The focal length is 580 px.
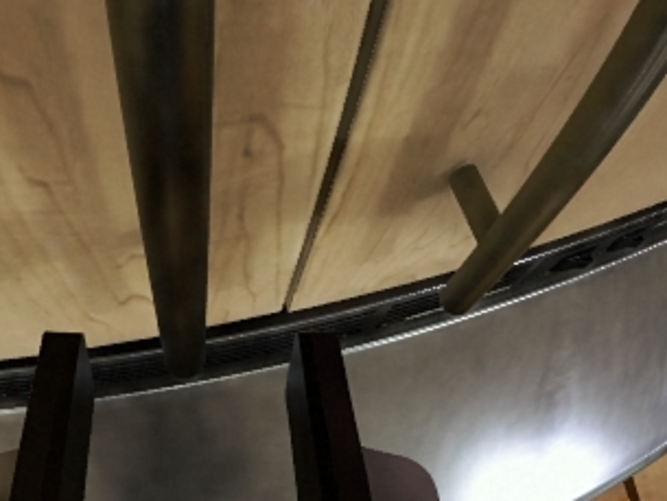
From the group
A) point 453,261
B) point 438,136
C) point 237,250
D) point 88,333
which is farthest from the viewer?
point 453,261

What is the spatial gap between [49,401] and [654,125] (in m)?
0.225

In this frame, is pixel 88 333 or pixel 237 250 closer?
pixel 237 250

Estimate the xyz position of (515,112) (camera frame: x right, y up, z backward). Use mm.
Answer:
(53, 37, -158)

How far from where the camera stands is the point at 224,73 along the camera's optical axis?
108 millimetres

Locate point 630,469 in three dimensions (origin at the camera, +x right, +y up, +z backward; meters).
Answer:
(0.214, -0.158, -0.362)

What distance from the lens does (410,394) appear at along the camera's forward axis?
316mm

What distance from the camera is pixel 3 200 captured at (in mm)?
118

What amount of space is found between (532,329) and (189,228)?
11.69 inches

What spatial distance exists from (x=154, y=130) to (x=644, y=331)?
39.7 cm

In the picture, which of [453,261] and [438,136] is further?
[453,261]

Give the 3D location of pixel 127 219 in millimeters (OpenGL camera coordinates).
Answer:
(-52, 7, -143)

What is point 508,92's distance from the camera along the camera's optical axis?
148 mm

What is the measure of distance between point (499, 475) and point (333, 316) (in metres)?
0.171

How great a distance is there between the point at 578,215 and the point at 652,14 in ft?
0.614

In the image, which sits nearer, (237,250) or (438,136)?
(438,136)

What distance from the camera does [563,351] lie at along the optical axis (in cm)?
34.9

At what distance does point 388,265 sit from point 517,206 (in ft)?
0.293

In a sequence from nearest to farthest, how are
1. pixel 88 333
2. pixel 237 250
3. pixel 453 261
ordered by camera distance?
pixel 237 250, pixel 88 333, pixel 453 261

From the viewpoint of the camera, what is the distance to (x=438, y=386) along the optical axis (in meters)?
0.322

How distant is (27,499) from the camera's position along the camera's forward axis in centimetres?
7.0

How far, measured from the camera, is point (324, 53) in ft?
0.373

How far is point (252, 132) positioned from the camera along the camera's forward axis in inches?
5.05
